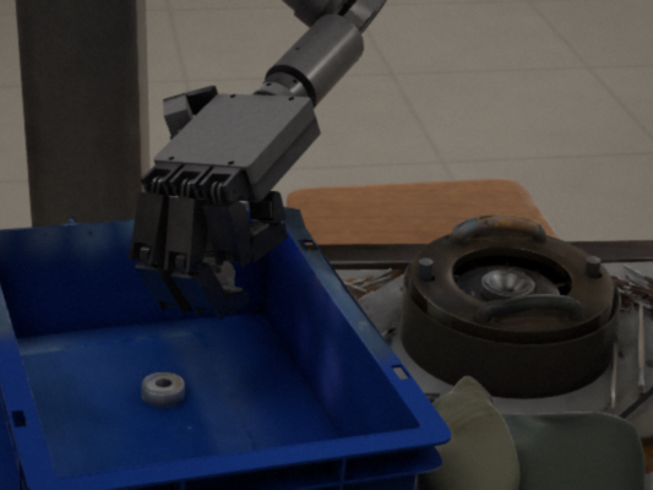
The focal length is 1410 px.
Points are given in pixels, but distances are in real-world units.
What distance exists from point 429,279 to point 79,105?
1.898 ft

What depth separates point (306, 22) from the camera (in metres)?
1.27

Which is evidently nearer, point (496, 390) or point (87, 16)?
point (496, 390)

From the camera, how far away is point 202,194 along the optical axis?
1077mm

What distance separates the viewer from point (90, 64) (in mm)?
1667

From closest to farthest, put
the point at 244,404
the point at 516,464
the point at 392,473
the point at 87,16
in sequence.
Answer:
the point at 392,473
the point at 516,464
the point at 244,404
the point at 87,16

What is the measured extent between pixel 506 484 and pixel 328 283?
234 millimetres

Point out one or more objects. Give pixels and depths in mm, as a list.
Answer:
- thick white ring (162, 391): 1214 mm

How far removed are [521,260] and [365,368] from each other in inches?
13.46

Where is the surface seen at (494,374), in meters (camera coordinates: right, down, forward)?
(0.151, 0.116, 1.269)

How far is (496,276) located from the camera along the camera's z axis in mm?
1348

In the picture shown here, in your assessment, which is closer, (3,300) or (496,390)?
(3,300)

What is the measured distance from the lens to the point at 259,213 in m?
1.12

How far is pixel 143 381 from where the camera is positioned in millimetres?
1226

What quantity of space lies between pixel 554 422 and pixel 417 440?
0.700 feet

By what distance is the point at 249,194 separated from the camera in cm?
108.7

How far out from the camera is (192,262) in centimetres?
108.2

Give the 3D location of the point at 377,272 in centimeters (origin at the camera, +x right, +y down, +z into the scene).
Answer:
(5.4, 2.9, 148.2)
